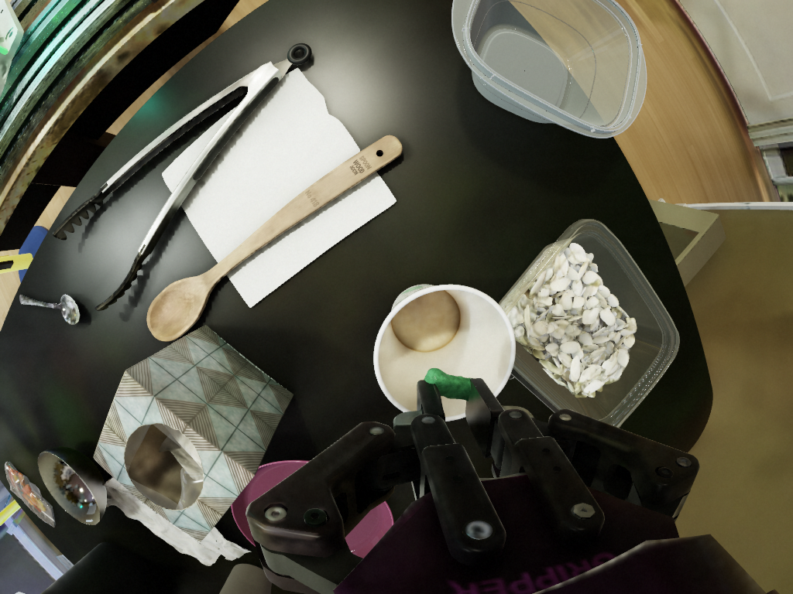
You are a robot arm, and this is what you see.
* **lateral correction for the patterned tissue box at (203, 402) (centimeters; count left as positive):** +15.8
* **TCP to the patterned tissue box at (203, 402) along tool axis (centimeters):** 5.6
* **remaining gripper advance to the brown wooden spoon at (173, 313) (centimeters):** 15.4
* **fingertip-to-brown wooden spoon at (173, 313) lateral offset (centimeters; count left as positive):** +23.7
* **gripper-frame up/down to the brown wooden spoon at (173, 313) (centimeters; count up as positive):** +0.8
